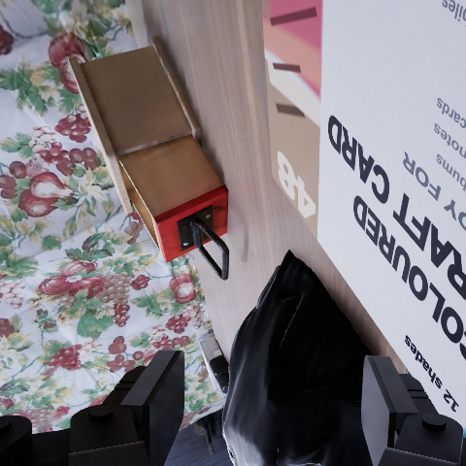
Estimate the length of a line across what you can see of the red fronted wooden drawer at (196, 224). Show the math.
True size ≈ 18.0 cm
Edge pixels: (151, 145), (227, 278)
Size in the image = √((227 - 151)² + (278 - 145)²) = 153 px
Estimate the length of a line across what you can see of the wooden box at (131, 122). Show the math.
True size ≈ 11.3 cm
Edge pixels: (96, 136), (188, 100)
Size in the image = √((188 - 96)² + (136 - 100)²) = 99 px
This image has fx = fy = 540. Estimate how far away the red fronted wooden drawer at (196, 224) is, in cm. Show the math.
Depth = focal length × true size / size in the image = 540 × 18.0 / 153 = 63.5 cm
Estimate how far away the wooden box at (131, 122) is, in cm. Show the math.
Depth = focal length × true size / size in the image = 540 × 11.3 / 99 = 61.6 cm
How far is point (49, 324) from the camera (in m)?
1.144
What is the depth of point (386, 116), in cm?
21.5
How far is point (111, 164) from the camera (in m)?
0.605
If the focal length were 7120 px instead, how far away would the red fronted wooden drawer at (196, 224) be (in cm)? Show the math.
Depth = focal length × true size / size in the image = 7120 × 18.0 / 153 = 837.6 cm
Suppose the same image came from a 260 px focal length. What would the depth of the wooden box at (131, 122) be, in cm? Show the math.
Depth = focal length × true size / size in the image = 260 × 11.3 / 99 = 29.7 cm
